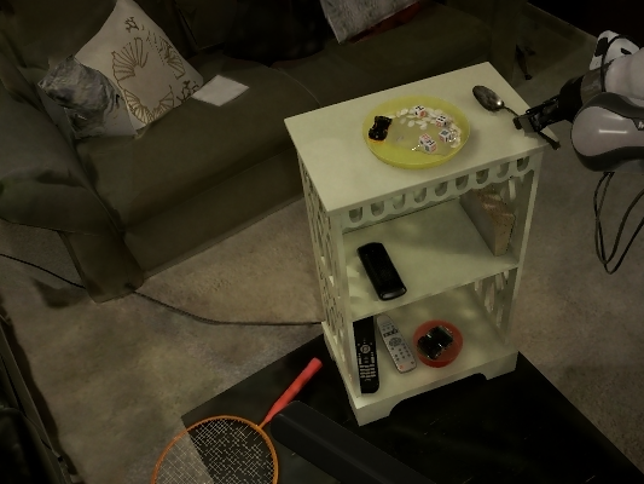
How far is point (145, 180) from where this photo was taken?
2.314m

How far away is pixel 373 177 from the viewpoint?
1134 millimetres

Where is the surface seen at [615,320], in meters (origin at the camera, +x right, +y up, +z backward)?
(0.959, -0.254, -2.205)

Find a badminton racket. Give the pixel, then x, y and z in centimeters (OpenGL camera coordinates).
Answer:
[306,375], at (-3.9, -33.6, -171.2)

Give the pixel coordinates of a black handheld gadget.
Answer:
(383, 274)

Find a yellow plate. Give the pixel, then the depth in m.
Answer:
(386,109), 1.234 m

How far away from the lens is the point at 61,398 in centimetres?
220.5

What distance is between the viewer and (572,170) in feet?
8.797

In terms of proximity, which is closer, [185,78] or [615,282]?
[615,282]

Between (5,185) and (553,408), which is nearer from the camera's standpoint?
(553,408)

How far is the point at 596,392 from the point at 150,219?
5.084 ft

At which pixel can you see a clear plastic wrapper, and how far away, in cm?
(442,136), 115.6 cm

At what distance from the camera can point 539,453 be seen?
1.546 meters

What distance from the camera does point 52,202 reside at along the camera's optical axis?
2.094m

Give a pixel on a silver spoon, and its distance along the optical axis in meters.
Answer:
[486,97], 1.228 meters

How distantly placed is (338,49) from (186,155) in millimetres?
783

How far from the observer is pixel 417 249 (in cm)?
146.8

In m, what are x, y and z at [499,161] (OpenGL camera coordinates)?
(0.299, 0.135, -1.139)

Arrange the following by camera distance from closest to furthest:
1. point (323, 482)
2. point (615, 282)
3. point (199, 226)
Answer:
1. point (323, 482)
2. point (615, 282)
3. point (199, 226)

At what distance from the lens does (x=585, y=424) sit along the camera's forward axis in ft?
5.186

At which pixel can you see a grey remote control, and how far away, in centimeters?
(402, 359), 162.8 centimeters

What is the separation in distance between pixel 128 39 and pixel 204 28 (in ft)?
1.210

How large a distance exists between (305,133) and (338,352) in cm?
64.1
